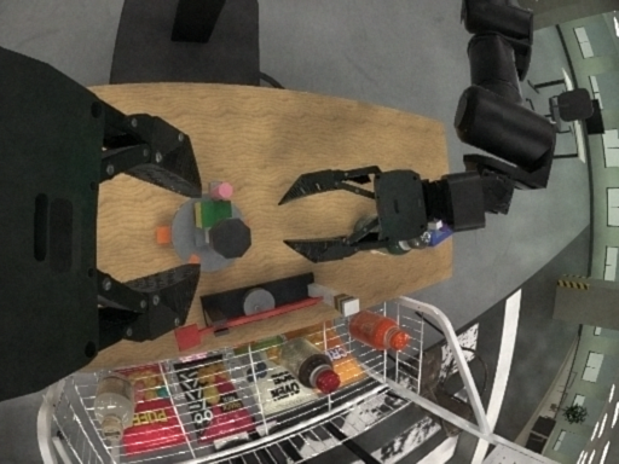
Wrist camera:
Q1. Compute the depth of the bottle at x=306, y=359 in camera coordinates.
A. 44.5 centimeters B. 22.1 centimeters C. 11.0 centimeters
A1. A

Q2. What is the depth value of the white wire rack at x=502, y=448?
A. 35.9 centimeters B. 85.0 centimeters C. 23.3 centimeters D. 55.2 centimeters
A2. A

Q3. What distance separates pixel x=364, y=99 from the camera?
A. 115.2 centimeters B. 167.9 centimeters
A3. B

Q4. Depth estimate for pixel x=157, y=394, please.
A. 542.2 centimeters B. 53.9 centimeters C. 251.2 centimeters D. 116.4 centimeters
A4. B

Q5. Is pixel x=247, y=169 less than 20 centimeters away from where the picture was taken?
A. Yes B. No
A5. B

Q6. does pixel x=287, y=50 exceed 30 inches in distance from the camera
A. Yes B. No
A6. A

